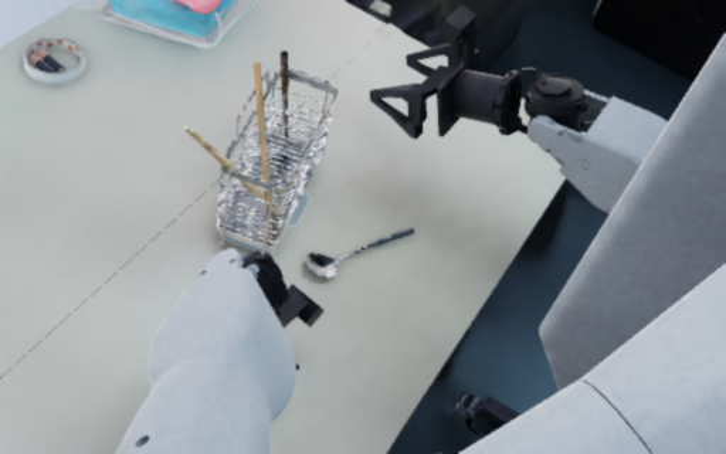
Operator: How far back from the lens is the wire basket at pixel (234, 219)? Use a full sentence.
Robot: The wire basket at pixel (234, 219) appears at a camera distance of 3.7 ft.
Operator: Which is at less depth: the point at (367, 148) or the point at (475, 108)? Use a full sentence.
Robot: Between the point at (367, 148) and the point at (475, 108), the one that comes first in depth is the point at (475, 108).
Operator: Work out which of the metal spoon at pixel (321, 266) and the point at (332, 34) is closer to the camera. Use a full sentence.
Robot: Of the point at (332, 34) and the metal spoon at pixel (321, 266), the one nearer the lens is the metal spoon at pixel (321, 266).
Operator: How far would I have to move to get from the metal spoon at pixel (321, 266) to the wire basket at pixel (234, 219) in a straight line? Use a full sentence.
Robot: Measured point to point, the metal spoon at pixel (321, 266) and the wire basket at pixel (234, 219) are 0.4 ft apart.
Operator: How far does the point at (481, 57) lie from the point of view of this shot? Use a full sentence.
Robot: The camera sees the point at (481, 57) at a depth of 8.2 ft.
Operator: what depth is the point at (297, 227) at
Use a full sentence.
Robot: The point at (297, 227) has a depth from the camera of 3.8 ft.
